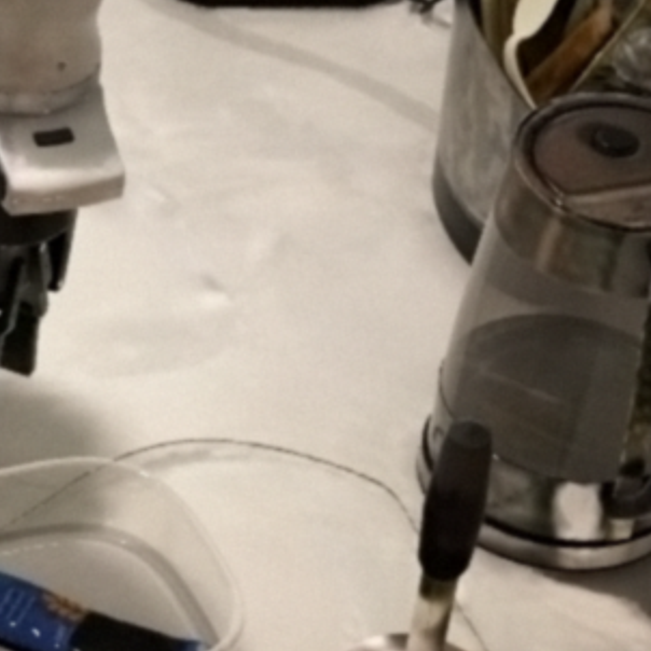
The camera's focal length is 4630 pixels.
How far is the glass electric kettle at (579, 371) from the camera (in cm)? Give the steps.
Physical size: about 25.2 cm
Edges: (547, 536), (635, 97)
Apparent size = sqrt((635 - 547)^2 + (536 - 97)^2) = 448 px
Depth = focal length * physical size / apparent size = 4630 * 25.2 / 448 = 260.4 cm
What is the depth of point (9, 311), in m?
2.49
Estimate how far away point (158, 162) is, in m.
2.90
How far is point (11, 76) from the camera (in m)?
2.38
